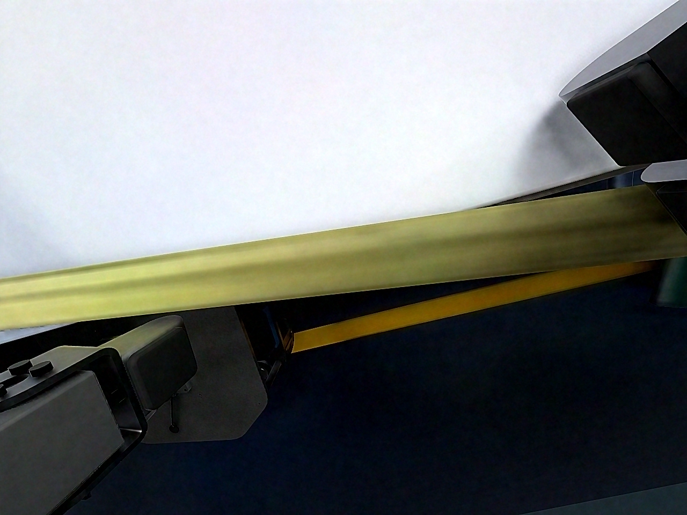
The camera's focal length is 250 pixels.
> Tell me the distance from the viewpoint to the long yellow strip located at [118, 284]. Measure in inches. Roughly is fine. Answer in a sentence.
From where the picture was taken, the long yellow strip located at [118, 284] is about 4 inches away.
> What's the distance to the surface at [116, 206] from the camera position in inches? Roughly is fine. Answer in a sentence.
The surface at [116, 206] appears at a camera distance of 4 inches.
> Judging from the image, how far is the surface at [116, 206] from the surface at [261, 445] in inches? Roughly is fine. Answer in a sentence.
The distance of the surface at [116, 206] from the surface at [261, 445] is about 63 inches.
> Tell me the distance from the viewpoint to the surface at [498, 487]. Measure in inches. Roughly is fine. Answer in a sentence.
The estimated depth of the surface at [498, 487] from the camera is 48 inches.
> How far back from the lens is the surface at [261, 445] in inches? Roughly is fine. Answer in a sentence.
The range from the camera to the surface at [261, 445] is 51 inches.
> Which is the far one, the surface at [680, 66] or the surface at [64, 278]? Answer in a sentence.
Of the pair the surface at [680, 66] and the surface at [64, 278], the one farther out is the surface at [64, 278].
> Depth of the surface at [597, 416] from the viewer in inches? Roughly is fine. Answer in a sentence.
From the viewpoint of this photo, the surface at [597, 416] is 41 inches away.
> How much distance separates the camera from the surface at [419, 435] in inches? Roughly is fine. Answer in a sentence.
The distance between the lens and the surface at [419, 435] is 46 inches.
